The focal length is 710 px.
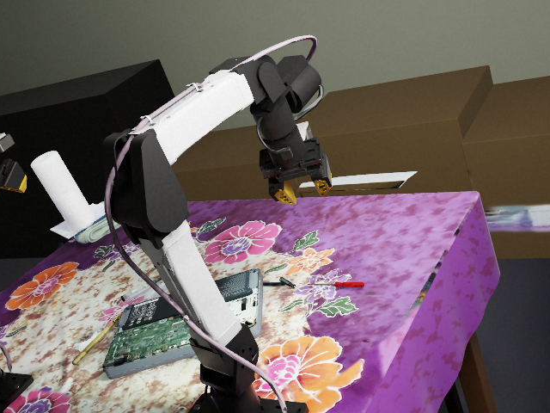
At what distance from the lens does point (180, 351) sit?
1269 millimetres

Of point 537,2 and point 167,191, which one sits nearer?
point 167,191

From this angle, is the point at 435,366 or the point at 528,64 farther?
the point at 528,64

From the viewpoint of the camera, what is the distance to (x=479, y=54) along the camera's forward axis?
2.754m

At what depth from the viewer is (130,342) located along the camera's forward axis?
1.333 m

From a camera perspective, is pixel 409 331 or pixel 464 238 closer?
pixel 409 331

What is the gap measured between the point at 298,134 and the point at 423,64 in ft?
6.355

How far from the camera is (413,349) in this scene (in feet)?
3.807

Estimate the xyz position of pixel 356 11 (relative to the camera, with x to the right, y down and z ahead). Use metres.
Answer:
(0.331, -0.793, 2.891)

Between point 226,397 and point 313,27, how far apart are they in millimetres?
2256

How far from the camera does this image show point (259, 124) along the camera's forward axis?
1.056 metres

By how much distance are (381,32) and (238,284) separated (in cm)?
179.9

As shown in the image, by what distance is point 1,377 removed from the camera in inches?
55.06

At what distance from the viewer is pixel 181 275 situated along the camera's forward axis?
0.944 metres

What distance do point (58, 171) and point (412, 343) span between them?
1.103 metres

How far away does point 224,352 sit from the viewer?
97.5cm

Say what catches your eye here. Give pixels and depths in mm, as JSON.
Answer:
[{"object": "folded pale green towel", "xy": [87, 236], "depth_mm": 1925}, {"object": "white paper roll", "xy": [76, 218], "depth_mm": 1916}, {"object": "wooden handled paintbrush", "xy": [88, 348], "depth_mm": 1413}]

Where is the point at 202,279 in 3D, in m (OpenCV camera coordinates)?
(-0.099, 0.099, 0.969)
